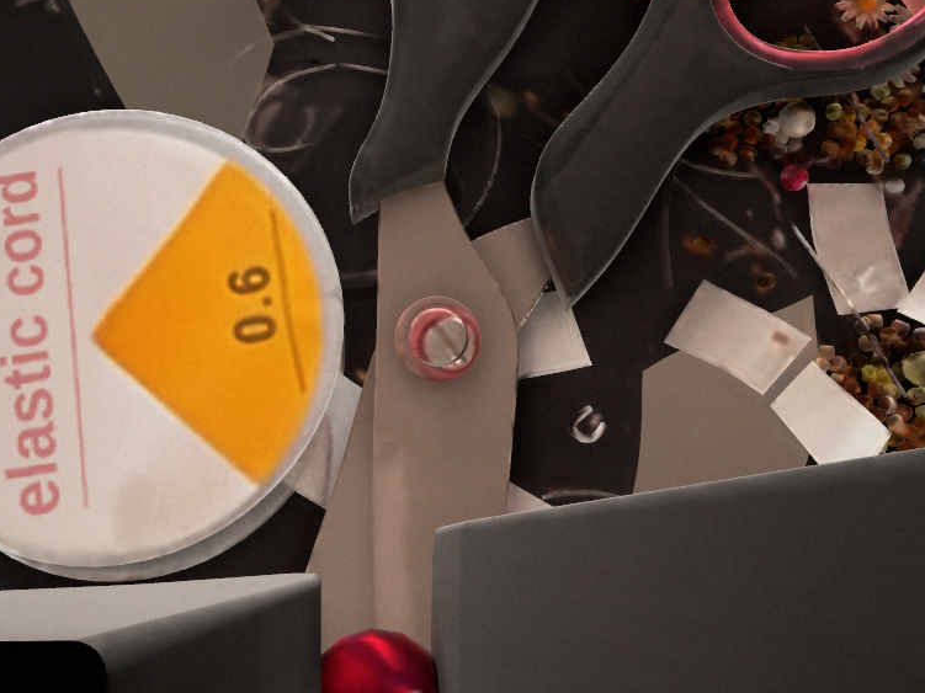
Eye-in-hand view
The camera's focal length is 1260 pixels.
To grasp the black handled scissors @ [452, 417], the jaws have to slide right.
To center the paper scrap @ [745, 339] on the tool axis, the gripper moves 2.2 in to the right and 0.1 in up.
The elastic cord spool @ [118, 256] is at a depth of 6.8 in.
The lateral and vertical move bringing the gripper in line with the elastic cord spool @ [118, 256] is 1.2 in to the left and 0.5 in up.
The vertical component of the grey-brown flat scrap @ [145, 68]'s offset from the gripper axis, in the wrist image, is 1.5 in up.
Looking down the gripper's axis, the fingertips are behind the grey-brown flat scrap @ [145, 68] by 4.8 in.
